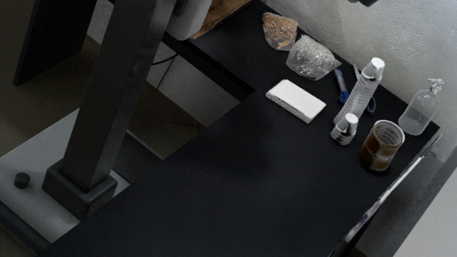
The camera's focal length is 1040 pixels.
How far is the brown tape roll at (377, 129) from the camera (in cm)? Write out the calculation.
True size ≈ 8.3 cm
Edge pixels: (369, 132), (397, 149)
Size in the image = √((397 - 369)² + (149 - 132)²) = 33 px
Depth = focal length · true size / size in the image = 1040 · 8.3 / 33 = 261.6 cm
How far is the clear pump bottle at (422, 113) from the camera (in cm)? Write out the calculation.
True size ≈ 7.2 cm
Edge pixels: (409, 105), (430, 119)
Size in the image = √((430 - 409)² + (119 - 105)²) = 25 px
Depth = focal length · true size / size in the image = 1040 · 7.2 / 25 = 299.5 cm
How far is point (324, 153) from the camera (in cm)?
271.7
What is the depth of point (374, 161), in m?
2.719
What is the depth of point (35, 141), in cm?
296.8
